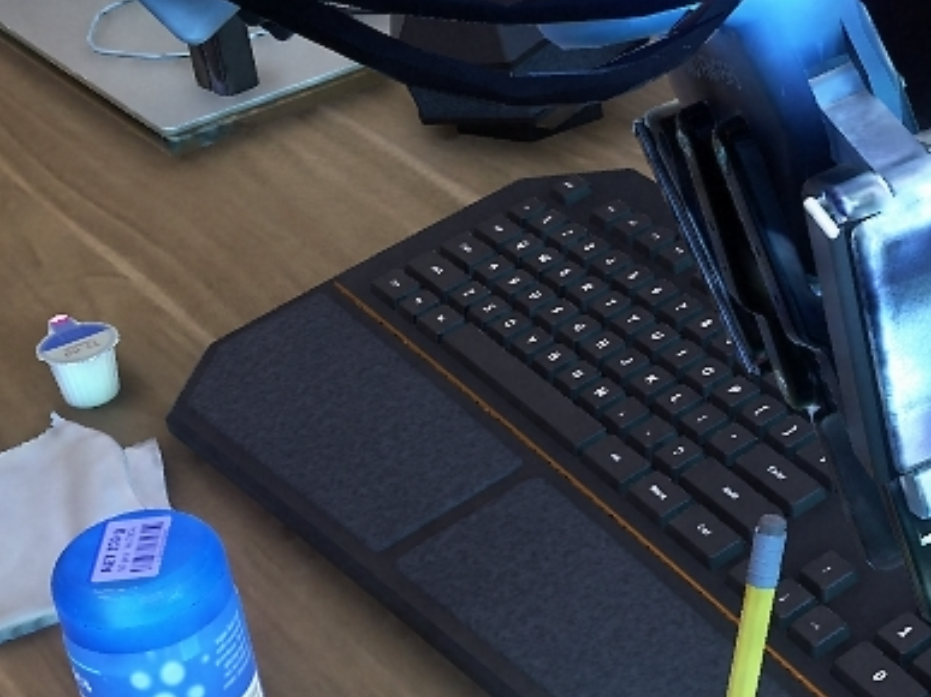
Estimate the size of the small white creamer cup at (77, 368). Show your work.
Physical span ≈ 4.2 cm
Endpoints: (76, 322), (79, 408)
Span in pixels = √((79 - 76)² + (408 - 322)²) = 86 px
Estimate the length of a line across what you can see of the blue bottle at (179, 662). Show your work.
Physical span ≈ 5.7 cm
Endpoints: (79, 693), (250, 641)
Span in pixels = √((250 - 79)² + (693 - 641)²) = 179 px
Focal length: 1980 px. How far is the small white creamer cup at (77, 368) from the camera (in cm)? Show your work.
Depth = focal length · physical span / span in pixels = 1980 · 4.2 / 86 = 96.7 cm
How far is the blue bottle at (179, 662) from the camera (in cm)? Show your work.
Depth = focal length · physical span / span in pixels = 1980 · 5.7 / 179 = 63.1 cm
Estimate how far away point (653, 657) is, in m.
0.686
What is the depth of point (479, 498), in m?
0.774
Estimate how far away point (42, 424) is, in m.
0.906
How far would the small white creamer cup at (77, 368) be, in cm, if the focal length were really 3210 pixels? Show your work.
Depth = focal length · physical span / span in pixels = 3210 · 4.2 / 86 = 156.8 cm
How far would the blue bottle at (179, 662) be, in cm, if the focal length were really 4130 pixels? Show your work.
Depth = focal length · physical span / span in pixels = 4130 · 5.7 / 179 = 131.5 cm
